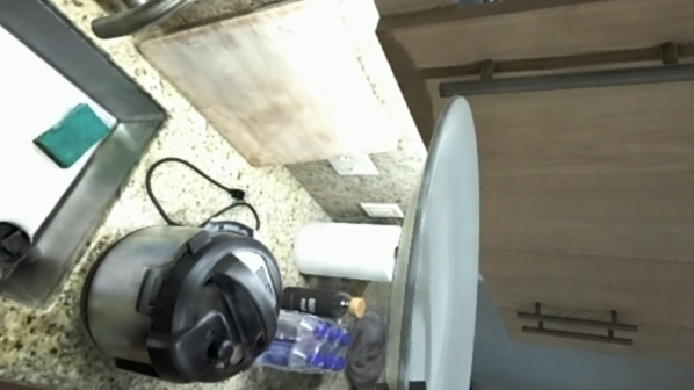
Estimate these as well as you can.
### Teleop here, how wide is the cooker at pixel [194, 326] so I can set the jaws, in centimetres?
Best guess: 17.8cm.

